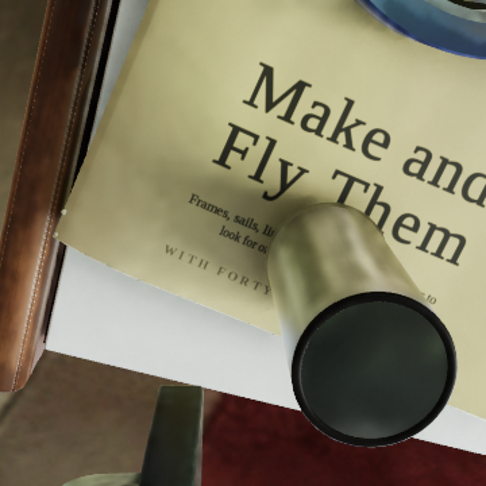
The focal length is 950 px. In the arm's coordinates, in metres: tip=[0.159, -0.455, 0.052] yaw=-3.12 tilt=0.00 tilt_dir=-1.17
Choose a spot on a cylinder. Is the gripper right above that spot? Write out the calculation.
Cylinder: pixel (351, 381)
Spot straight below the gripper: (373, 371)
Gap right in the picture ~ -0.004 m
Gap up in the picture ~ -0.002 m
Picture right, in the arm's axes = (cos(yaw), sin(yaw)) = (cos(-3.12), sin(-3.12)) = (-1.000, -0.022)
Picture up, in the arm's axes = (-sin(yaw), cos(yaw)) = (0.022, -1.000)
Move = gap right * picture right + gap up * picture up = -0.004 * (-1.000, -0.022) + (-0.002) * (0.022, -1.000) = (0.004, 0.002) m
New position = tip + move = (0.159, -0.455) + (0.004, 0.002) = (0.163, -0.453) m
Length of the move = sqrt(0.004**2 + 0.002**2) = 0.004 m
Lined up (within 0.02 m)? 0.004 < 0.02, so yes
